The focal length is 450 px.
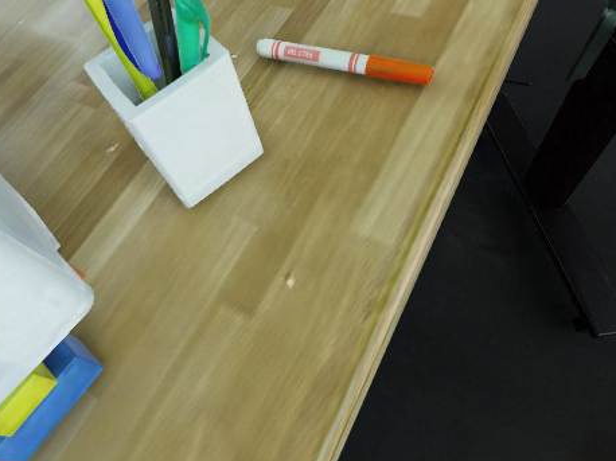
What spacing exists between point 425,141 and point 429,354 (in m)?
0.761

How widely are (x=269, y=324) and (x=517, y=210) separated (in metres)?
0.972

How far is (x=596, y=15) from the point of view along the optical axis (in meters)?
1.322

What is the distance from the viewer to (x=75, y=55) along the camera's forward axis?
0.395 metres

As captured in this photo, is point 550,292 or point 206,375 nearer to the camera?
point 206,375

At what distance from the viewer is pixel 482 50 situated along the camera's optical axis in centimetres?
33.3

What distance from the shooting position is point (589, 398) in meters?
0.931

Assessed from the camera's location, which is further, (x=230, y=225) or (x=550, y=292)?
(x=550, y=292)

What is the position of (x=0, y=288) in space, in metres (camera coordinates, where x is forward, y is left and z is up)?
(0.167, 0.123, -0.023)

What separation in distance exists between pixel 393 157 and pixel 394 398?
2.490 ft

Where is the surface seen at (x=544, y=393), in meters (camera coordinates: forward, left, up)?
(0.941, -0.419, -0.287)

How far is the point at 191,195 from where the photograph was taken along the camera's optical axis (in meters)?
0.292

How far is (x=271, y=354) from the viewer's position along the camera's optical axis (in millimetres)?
256

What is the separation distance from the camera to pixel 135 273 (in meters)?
0.286

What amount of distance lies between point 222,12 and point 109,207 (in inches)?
8.51

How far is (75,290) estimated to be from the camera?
20.6cm

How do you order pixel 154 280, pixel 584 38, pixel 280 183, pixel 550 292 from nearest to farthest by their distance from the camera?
pixel 154 280
pixel 280 183
pixel 550 292
pixel 584 38

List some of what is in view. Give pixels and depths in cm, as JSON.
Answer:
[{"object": "small blue box", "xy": [32, 399], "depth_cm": 21.8}]
